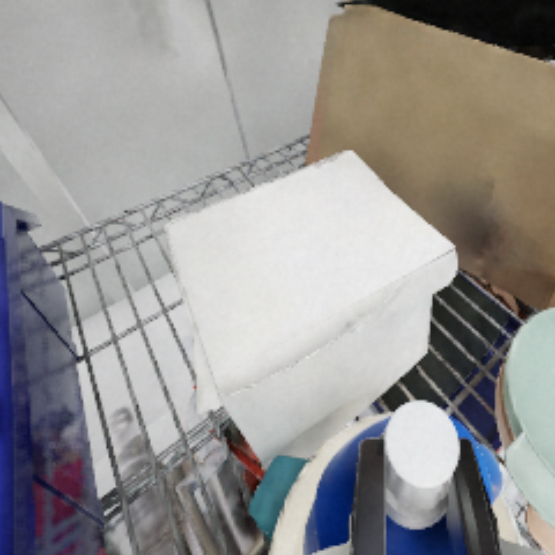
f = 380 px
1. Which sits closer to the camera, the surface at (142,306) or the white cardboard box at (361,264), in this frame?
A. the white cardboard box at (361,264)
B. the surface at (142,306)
A
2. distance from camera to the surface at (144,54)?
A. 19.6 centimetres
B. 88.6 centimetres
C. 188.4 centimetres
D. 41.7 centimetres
B
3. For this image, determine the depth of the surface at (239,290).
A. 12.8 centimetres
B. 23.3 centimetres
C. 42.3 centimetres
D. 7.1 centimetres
B
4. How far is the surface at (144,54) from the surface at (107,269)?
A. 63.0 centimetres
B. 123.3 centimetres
A
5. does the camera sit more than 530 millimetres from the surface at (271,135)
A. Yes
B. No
A
